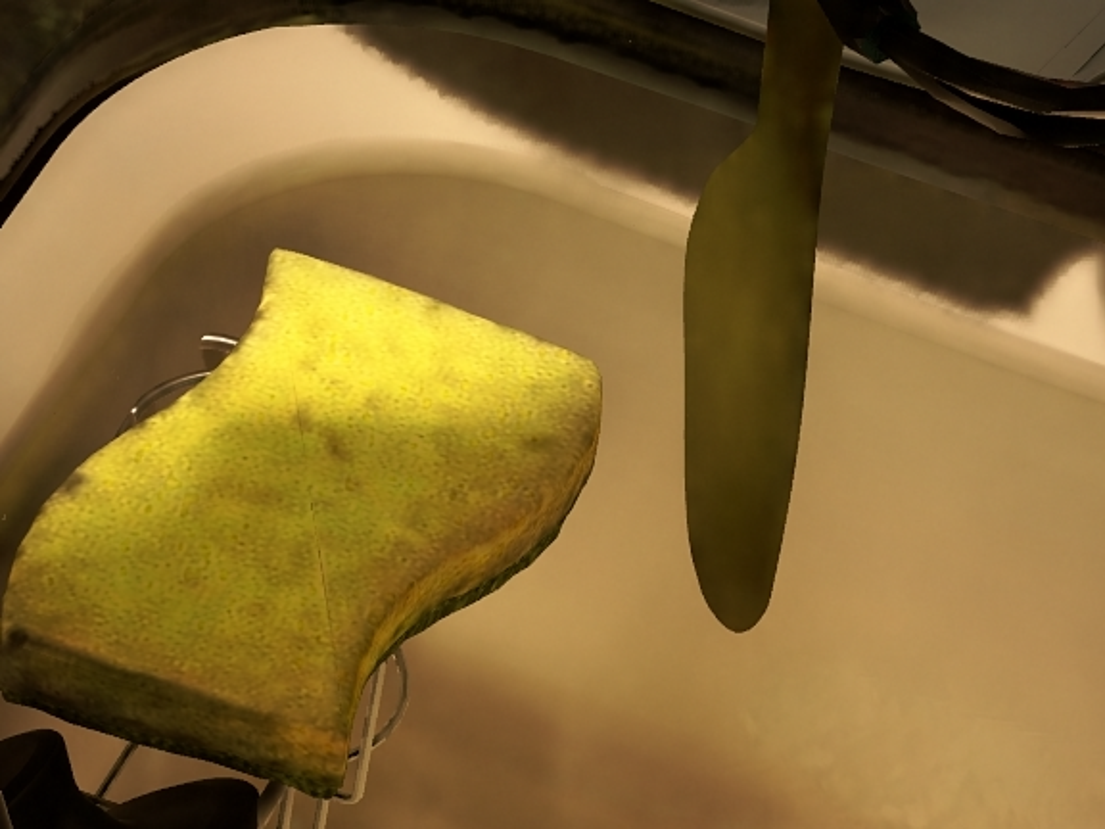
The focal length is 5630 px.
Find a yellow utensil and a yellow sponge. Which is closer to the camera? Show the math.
Yellow utensil: at (737, 486), depth ≈ 88.9 cm
Yellow sponge: at (309, 545), depth ≈ 104.1 cm
Comparison: 88.9 < 104.1
Answer: yellow utensil
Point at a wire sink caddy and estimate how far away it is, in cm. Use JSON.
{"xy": [365, 753], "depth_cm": 109.5}
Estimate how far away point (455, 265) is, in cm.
112.8
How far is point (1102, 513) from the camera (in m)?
1.109
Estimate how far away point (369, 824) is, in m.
1.196
